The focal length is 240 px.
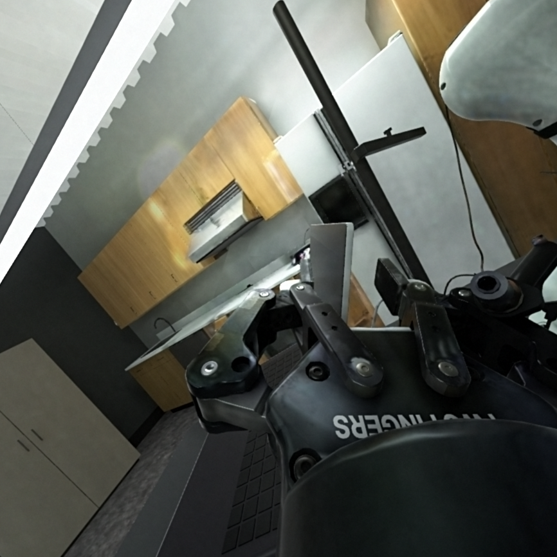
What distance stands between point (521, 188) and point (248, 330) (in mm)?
1954

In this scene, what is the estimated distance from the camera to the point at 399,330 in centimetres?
9.5

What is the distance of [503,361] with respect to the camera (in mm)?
98

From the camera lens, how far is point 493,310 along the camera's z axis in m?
0.092

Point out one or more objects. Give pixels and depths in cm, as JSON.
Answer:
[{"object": "black cylinder", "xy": [535, 259], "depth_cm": 44.0}]

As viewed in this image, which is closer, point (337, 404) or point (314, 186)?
point (337, 404)

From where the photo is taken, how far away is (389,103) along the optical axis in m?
1.239

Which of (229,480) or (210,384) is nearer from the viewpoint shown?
(210,384)

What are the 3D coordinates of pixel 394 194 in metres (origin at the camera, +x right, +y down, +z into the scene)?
(0.717, -0.518, 1.396)

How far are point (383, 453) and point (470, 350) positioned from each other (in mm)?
102

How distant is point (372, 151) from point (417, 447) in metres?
0.528

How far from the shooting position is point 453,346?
77 millimetres

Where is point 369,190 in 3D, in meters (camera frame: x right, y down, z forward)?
(0.201, -0.193, 0.500)

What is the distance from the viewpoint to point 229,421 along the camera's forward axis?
0.083 meters

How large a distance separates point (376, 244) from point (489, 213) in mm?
622

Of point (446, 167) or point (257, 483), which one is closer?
point (257, 483)

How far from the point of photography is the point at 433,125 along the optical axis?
3.985 ft

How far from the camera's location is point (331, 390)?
7.4 centimetres
